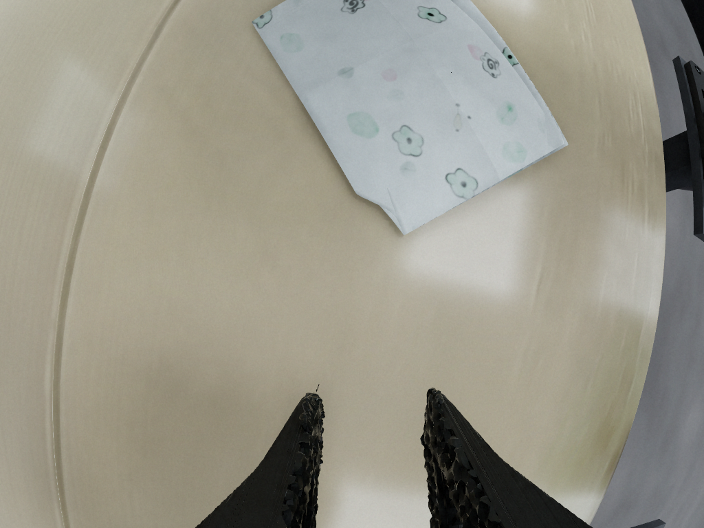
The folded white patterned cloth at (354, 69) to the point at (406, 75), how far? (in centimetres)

3.0

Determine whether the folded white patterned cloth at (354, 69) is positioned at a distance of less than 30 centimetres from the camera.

yes

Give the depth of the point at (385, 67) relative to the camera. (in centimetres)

17.5

